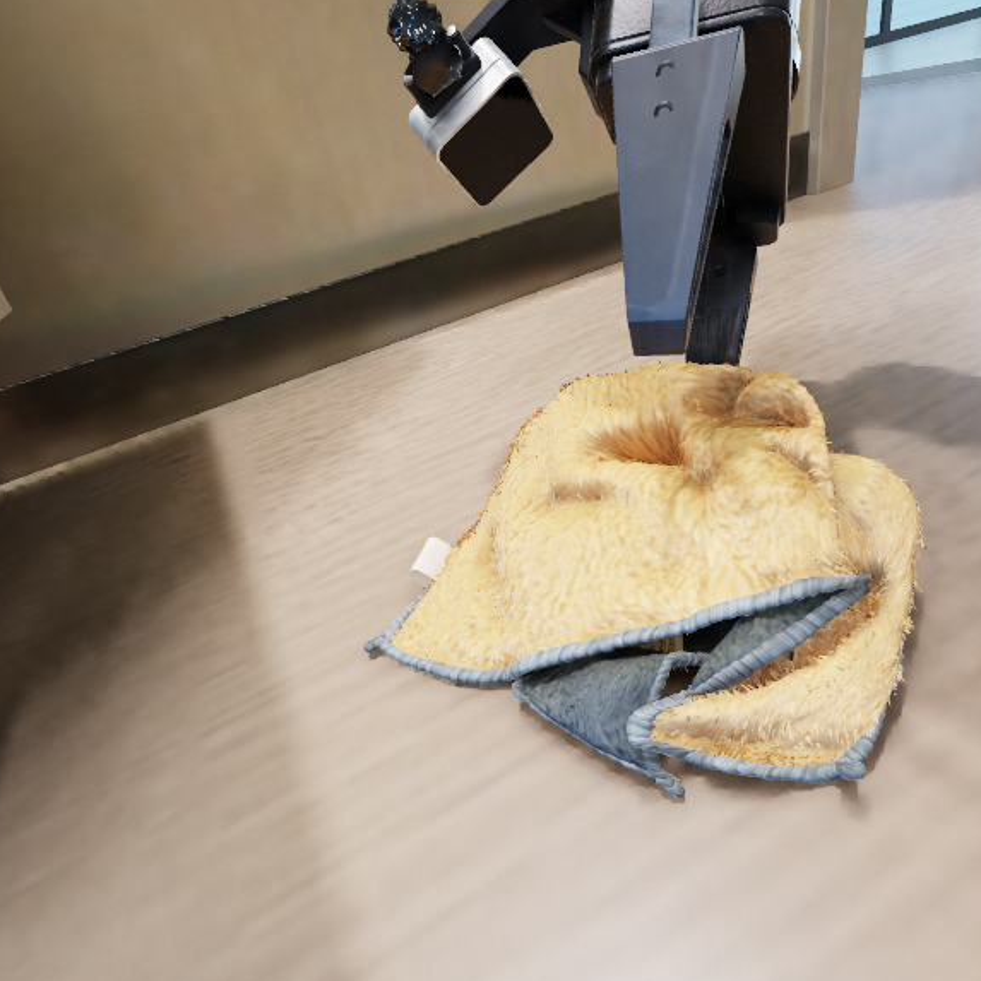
The real width of the orange cloth is roughly 4.7 inches.
Relative to the camera, the orange cloth sits at a depth of 6.7 inches.
